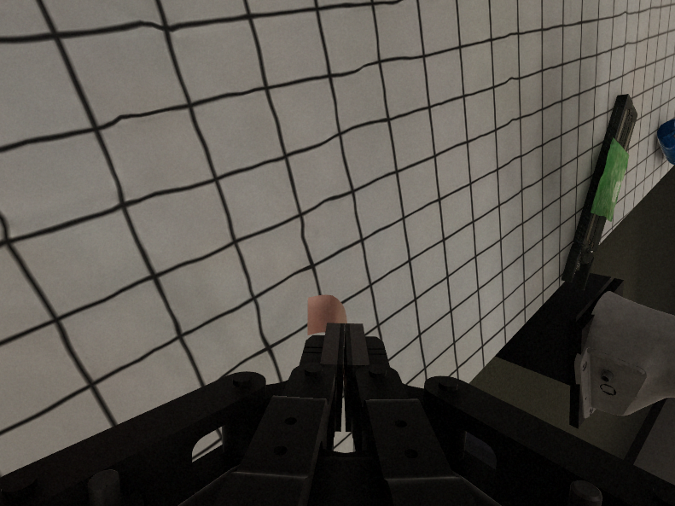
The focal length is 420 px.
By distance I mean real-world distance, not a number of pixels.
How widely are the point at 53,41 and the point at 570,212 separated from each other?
55.8 centimetres

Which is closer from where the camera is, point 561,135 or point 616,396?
point 561,135

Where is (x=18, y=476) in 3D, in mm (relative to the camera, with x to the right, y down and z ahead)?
(-55, 39, 72)

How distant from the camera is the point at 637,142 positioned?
0.659 meters

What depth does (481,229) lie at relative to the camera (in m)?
0.408

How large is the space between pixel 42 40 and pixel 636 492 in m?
0.236

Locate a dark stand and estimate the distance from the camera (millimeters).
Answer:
[627,120], 571 millimeters

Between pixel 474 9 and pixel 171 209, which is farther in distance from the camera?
pixel 474 9

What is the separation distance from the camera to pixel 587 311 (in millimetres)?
648

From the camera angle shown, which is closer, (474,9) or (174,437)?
(174,437)

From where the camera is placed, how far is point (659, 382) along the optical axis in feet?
1.923

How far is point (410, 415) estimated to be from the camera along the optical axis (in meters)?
0.086

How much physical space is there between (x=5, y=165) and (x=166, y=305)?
92 millimetres

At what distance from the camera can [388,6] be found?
0.930ft

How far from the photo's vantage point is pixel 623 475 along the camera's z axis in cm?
7.6

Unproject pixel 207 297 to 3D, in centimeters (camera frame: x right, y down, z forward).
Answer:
(-7.3, 2.5, 23.6)

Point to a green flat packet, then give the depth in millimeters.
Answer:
(618,170), 568 millimeters

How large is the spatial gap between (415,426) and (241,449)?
4.9 centimetres

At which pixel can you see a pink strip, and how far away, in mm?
(316, 319), 196 mm

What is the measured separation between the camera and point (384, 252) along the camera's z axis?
32.4 centimetres
